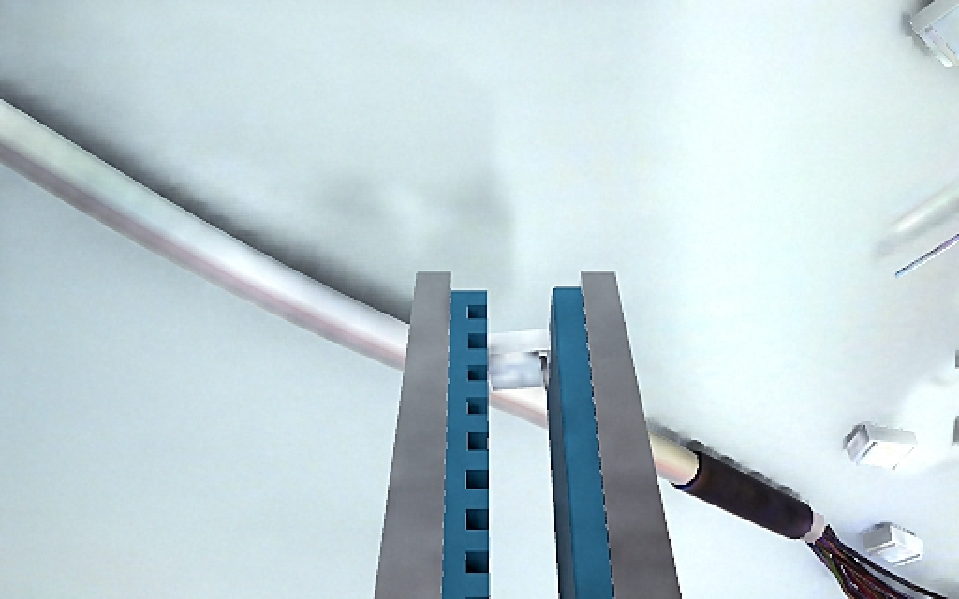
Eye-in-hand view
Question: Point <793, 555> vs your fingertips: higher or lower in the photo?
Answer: Lower.

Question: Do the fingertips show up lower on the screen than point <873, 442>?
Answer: No.

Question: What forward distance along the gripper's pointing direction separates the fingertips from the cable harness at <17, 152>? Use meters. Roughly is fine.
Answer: 0.01 m.

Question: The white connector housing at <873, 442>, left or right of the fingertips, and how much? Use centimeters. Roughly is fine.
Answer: Right 6 cm.

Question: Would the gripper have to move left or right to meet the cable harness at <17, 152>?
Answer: Left.

